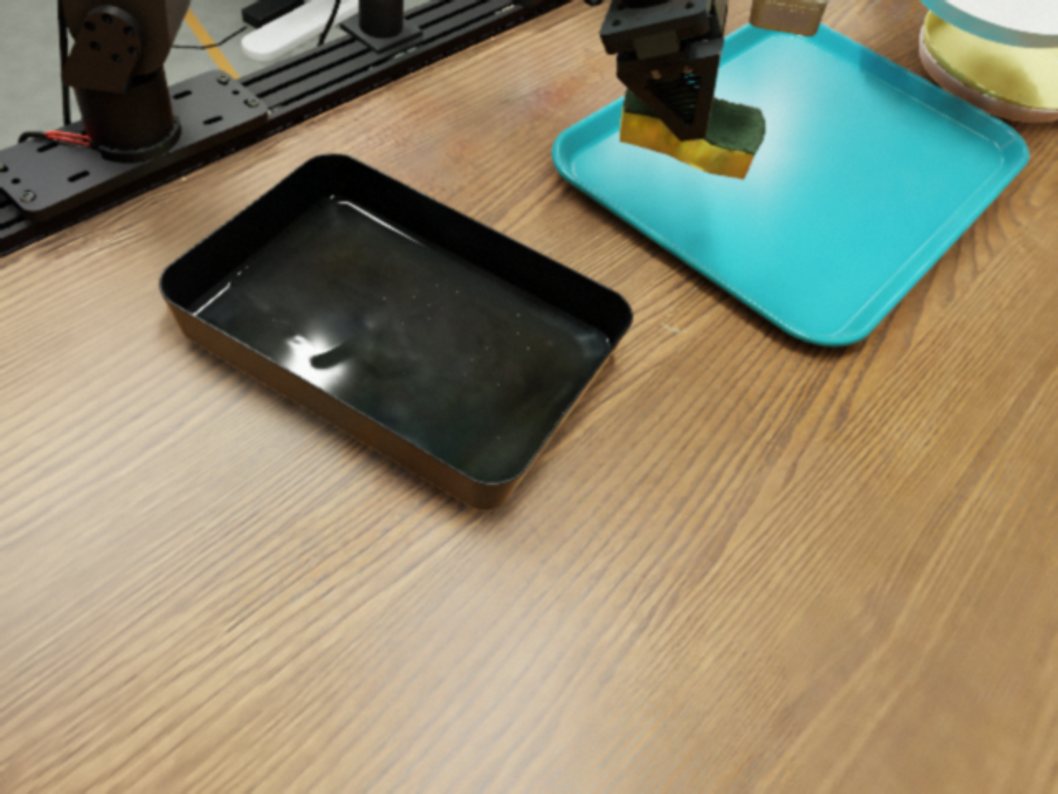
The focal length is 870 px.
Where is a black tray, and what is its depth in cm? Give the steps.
Position in the image: (445, 371)
Edge pixels: (235, 216), (568, 414)
Size in pixels = sqrt((568 - 235)^2 + (414 - 216)^2) = 387 px
True size ≈ 26.7 cm
Depth = focal length * true size / size in pixels = 870 * 26.7 / 387 = 60.0 cm
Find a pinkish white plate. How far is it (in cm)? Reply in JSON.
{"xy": [957, 85], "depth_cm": 88.0}
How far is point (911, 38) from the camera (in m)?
0.96
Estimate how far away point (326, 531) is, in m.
0.51
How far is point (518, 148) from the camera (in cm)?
75.2
